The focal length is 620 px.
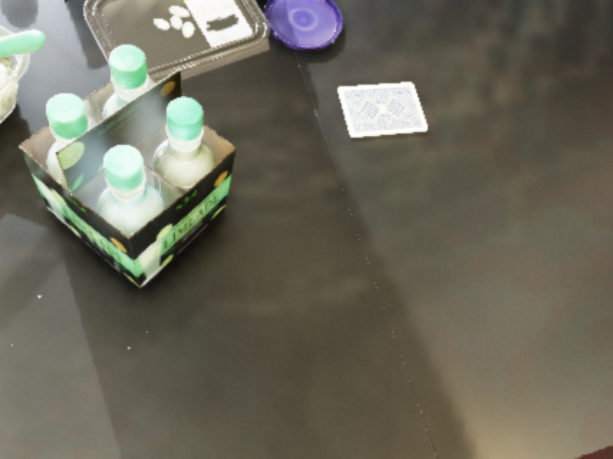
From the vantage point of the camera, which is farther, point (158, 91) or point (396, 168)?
point (396, 168)

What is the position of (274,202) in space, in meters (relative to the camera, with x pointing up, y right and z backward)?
(0.026, -0.030, -0.602)

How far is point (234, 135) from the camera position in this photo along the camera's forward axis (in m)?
0.624

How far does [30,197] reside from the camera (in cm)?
56.0

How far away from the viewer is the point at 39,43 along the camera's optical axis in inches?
21.05

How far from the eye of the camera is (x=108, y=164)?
0.402 meters

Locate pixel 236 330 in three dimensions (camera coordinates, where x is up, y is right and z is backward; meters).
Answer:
(-0.088, -0.061, -0.544)

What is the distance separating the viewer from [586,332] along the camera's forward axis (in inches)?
23.82

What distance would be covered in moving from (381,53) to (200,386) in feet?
1.357

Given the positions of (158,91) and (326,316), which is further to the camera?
(326,316)

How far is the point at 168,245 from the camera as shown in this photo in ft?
1.700

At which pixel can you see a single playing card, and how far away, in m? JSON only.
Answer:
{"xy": [399, 98], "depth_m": 0.678}

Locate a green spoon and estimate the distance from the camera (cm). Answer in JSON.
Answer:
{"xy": [26, 38], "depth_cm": 53.6}

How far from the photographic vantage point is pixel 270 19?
0.691 metres

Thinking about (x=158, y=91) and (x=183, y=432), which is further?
(x=183, y=432)

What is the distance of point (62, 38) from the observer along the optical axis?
0.635 m

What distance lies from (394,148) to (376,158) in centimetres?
2.4

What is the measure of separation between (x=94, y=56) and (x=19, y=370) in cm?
31.9

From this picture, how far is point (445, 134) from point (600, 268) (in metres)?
0.210
